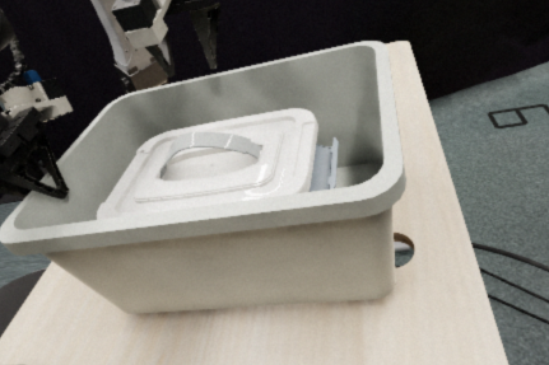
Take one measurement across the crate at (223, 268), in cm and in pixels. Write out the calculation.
Physical size ≈ 30.3 cm
Edge pixels: (184, 80), (216, 308)
Apparent size = √((216 - 184)² + (308 - 80)²) = 230 px
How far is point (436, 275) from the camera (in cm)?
43.9
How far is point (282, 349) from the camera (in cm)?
42.3
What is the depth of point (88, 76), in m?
1.940
